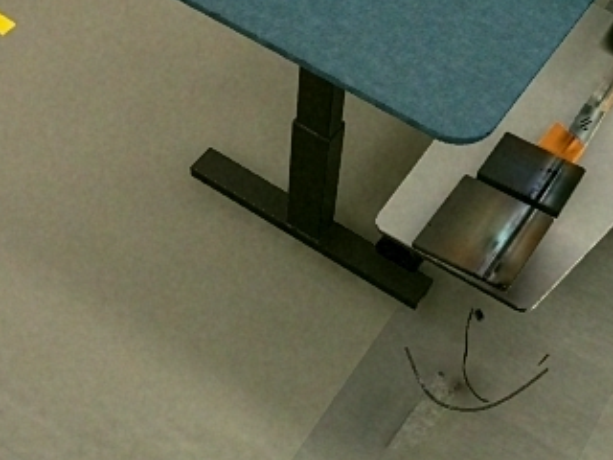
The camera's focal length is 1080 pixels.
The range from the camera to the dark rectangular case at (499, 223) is 2.04 m.
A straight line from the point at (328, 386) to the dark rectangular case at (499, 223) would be 0.45 m long.
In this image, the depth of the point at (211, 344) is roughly 2.10 m.
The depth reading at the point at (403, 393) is 2.06 m.
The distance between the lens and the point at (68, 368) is 2.07 m.
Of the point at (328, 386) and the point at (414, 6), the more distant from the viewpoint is the point at (328, 386).
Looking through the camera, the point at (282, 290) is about 2.17 m away.
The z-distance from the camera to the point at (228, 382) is 2.06 m.
